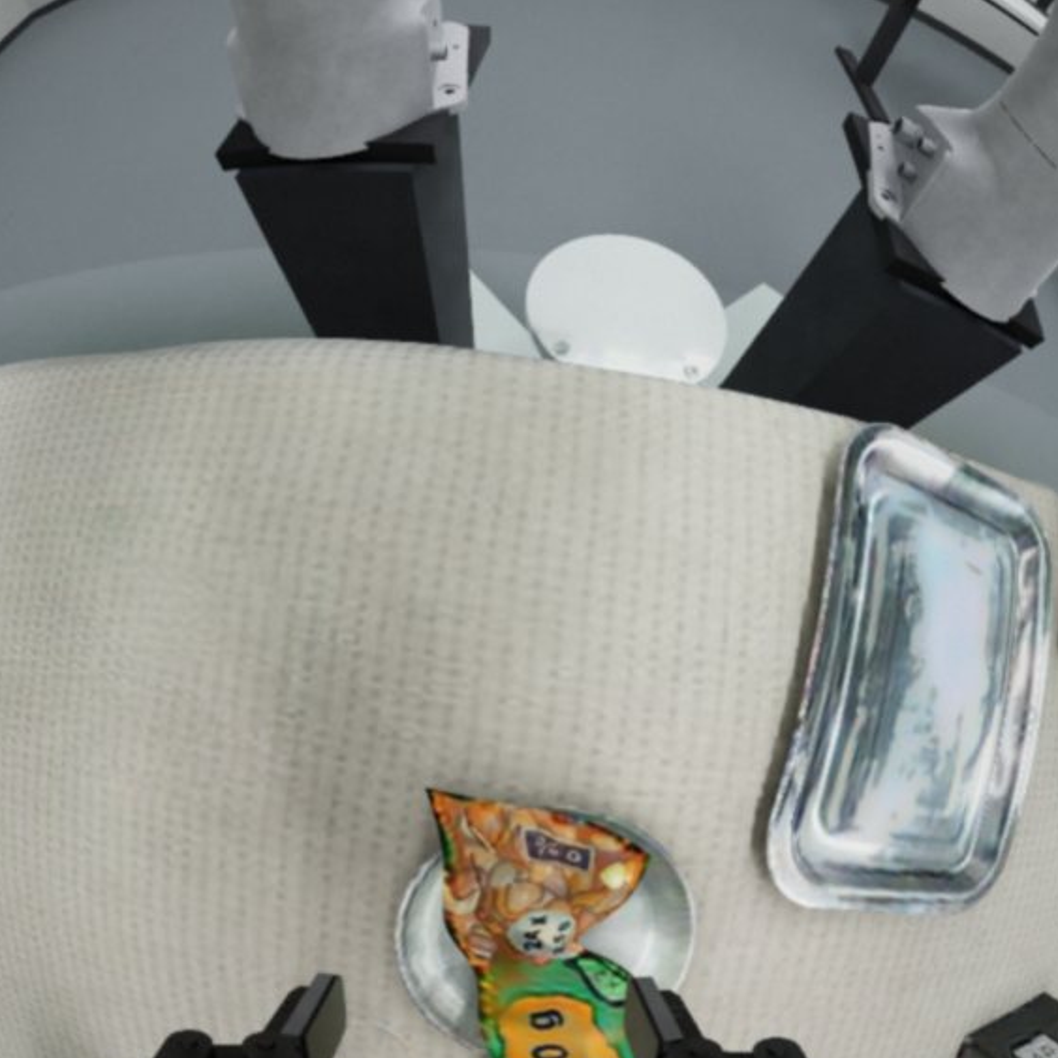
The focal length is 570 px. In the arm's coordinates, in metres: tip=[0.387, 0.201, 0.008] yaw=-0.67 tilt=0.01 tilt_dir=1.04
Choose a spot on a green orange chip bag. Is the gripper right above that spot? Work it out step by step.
Green orange chip bag: at (500, 854)
Where the gripper would land: (488, 918)
Gap right in the picture ≈ 0.005 m
Gap up in the picture ≈ 0.028 m
Picture right, in the arm's axes = (cos(yaw), sin(yaw)) = (cos(-0.67), sin(-0.67)) = (0.784, -0.621)
Picture up, in the arm's axes = (-sin(yaw), cos(yaw)) = (0.621, 0.784)
Move = gap right × picture right + gap up × picture up = 0.005 × (0.784, -0.621) + 0.028 × (0.621, 0.784) = (0.021, 0.019) m
New position = tip + move = (0.387, 0.201) + (0.021, 0.019) = (0.408, 0.220) m
Distance to move = √(0.021² + 0.019²) = 0.028 m
Lined up (within 0.02 m)? 0.028 ≥ 0.02, so no
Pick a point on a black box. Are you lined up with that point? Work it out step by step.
Black box: at (968, 1043)
Where the gripper would land: (488, 918)
Gap right in the picture ≈ 0.341 m
Gap up in the picture ≈ -0.188 m
Picture right, in the arm's axes = (cos(yaw), sin(yaw)) = (cos(-0.67), sin(-0.67)) = (0.784, -0.621)
Picture up, in the arm's axes = (-sin(yaw), cos(yaw)) = (0.621, 0.784)
Move = gap right × picture right + gap up × picture up = 0.341 × (0.784, -0.621) + (-0.188) × (0.621, 0.784) = (0.151, -0.359) m
New position = tip + move = (0.387, 0.201) + (0.151, -0.359) = (0.538, -0.158) m
Distance to move = √(0.151² + (-0.359)²) = 0.389 m
Lined up (within 0.02 m)? 0.389 ≥ 0.02, so no
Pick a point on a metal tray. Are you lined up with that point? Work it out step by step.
Metal tray: at (899, 786)
Where the gripper would land: (488, 918)
Gap right in the picture ≈ 0.228 m
Gap up in the picture ≈ 0.031 m
Picture right, in the arm's axes = (cos(yaw), sin(yaw)) = (cos(-0.67), sin(-0.67)) = (0.784, -0.621)
Picture up, in the arm's axes = (-sin(yaw), cos(yaw)) = (0.621, 0.784)
Move = gap right × picture right + gap up × picture up = 0.228 × (0.784, -0.621) + 0.031 × (0.621, 0.784) = (0.198, -0.117) m
New position = tip + move = (0.387, 0.201) + (0.198, -0.117) = (0.585, 0.084) m
Distance to move = √(0.198² + (-0.117)²) = 0.230 m
Lined up (within 0.02 m)? 0.230 ≥ 0.02, so no
